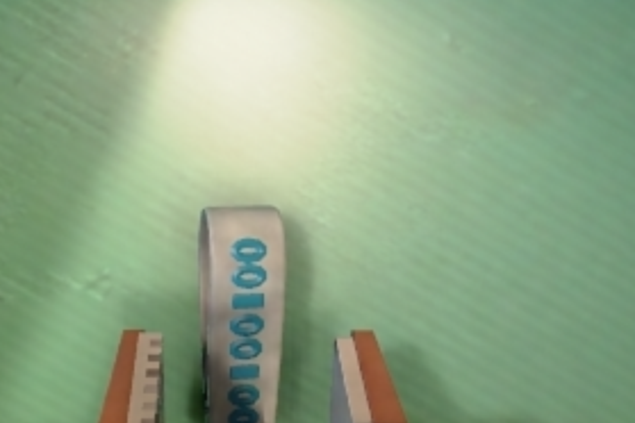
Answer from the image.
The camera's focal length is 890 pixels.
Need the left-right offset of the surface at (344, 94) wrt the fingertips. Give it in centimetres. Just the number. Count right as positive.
2.1
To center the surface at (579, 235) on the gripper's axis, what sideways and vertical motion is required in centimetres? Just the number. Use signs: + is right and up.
[7.0, 0.9]
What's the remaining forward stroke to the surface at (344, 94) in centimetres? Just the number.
4.7
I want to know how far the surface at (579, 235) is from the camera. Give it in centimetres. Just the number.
18.6
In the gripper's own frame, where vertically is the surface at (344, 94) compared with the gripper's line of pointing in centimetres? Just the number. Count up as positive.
3.6
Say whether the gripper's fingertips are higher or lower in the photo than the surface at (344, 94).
lower
